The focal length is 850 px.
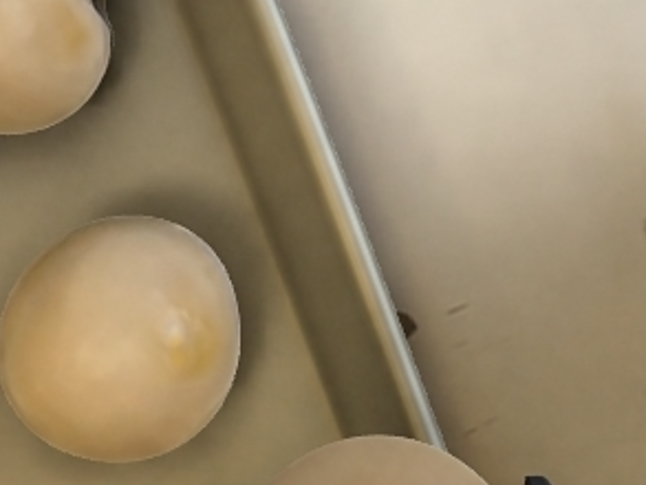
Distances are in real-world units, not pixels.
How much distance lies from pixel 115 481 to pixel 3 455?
28mm

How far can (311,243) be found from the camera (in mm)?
190

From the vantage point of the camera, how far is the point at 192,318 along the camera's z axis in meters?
0.184

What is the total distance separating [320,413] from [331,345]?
0.021 meters

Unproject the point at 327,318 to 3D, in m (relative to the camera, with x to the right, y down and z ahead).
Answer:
(0.001, 0.017, 0.196)

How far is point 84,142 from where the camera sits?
216 mm

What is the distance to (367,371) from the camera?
18.8 cm

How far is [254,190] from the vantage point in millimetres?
209

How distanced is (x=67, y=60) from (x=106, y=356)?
0.065 m

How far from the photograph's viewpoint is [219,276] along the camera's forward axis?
7.59 inches

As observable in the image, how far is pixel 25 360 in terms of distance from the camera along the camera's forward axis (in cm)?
18.4

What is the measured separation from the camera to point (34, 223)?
21.8cm

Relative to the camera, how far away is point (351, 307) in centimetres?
18.5

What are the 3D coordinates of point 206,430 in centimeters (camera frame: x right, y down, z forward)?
(-2.8, 4.5, 21.3)

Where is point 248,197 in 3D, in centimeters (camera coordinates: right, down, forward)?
(-1.8, -1.1, 21.0)
